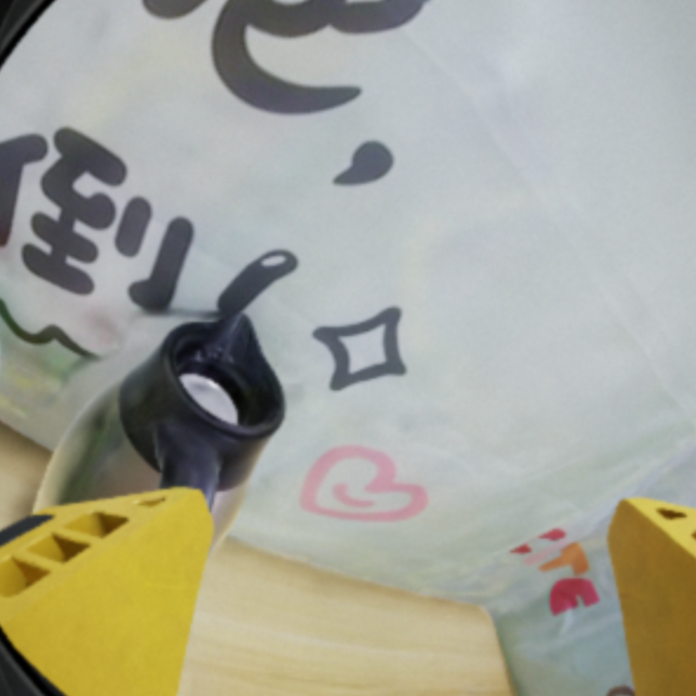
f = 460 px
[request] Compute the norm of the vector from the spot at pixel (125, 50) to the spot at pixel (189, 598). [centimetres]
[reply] 23.6 centimetres
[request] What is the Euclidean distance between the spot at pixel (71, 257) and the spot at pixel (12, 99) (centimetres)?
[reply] 10.1 centimetres
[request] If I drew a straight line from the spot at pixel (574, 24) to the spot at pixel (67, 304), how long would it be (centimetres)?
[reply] 33.8 centimetres
